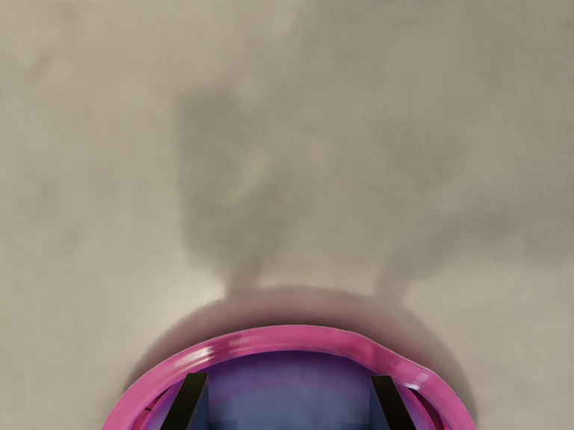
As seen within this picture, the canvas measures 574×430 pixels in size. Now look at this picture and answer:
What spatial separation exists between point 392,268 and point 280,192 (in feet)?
0.189

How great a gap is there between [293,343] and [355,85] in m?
0.100

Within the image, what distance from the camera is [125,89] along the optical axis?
0.110 m

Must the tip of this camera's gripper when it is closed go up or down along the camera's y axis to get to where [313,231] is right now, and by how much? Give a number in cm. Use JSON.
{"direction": "up", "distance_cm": 5.9}

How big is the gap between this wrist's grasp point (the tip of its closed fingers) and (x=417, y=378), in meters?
0.052

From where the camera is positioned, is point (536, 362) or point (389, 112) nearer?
point (389, 112)

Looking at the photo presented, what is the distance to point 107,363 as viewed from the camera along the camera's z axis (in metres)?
0.135

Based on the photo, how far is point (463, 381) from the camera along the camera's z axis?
0.141 metres

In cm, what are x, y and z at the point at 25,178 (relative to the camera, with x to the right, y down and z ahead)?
(-10.2, -1.4, 11.7)

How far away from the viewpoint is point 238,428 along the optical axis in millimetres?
100

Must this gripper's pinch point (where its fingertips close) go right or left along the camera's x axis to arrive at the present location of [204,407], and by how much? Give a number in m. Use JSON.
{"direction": "left", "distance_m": 0.027}

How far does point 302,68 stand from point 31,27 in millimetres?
96

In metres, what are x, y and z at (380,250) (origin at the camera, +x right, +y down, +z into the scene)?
(0.039, 0.015, 0.125)

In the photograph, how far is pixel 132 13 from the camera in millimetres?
105

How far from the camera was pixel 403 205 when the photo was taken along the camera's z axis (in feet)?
0.398

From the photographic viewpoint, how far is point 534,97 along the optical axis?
113mm

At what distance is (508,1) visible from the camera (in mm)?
106

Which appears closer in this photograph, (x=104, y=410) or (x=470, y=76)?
(x=470, y=76)

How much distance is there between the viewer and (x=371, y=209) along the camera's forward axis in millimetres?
122

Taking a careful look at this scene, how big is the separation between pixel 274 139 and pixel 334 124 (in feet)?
0.077

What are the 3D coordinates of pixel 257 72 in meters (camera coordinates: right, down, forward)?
(-0.011, -0.052, 0.110)

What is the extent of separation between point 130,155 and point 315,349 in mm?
103

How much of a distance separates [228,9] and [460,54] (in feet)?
0.278

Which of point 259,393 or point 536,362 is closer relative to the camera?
point 259,393

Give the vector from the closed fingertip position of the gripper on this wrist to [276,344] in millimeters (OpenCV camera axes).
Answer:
(-4, -15, 9)
